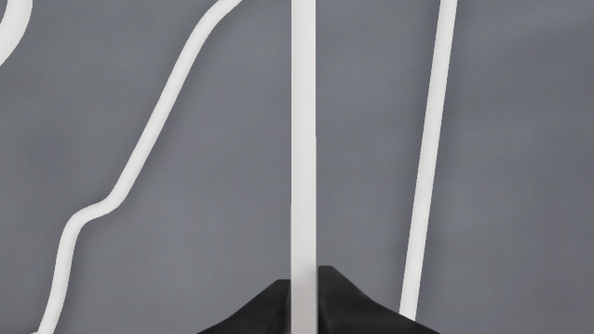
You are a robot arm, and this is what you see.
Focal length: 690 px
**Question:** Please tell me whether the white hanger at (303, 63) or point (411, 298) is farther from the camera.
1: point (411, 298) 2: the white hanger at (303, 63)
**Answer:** 1: point (411, 298)

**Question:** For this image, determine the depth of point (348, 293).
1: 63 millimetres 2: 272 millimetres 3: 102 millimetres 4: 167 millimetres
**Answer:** 3: 102 millimetres

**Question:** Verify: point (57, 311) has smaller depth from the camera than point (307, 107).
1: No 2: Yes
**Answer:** 1: No

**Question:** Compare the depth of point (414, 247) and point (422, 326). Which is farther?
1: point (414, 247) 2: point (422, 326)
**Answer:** 1: point (414, 247)

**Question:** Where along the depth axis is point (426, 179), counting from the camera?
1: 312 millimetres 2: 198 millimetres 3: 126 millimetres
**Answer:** 2: 198 millimetres

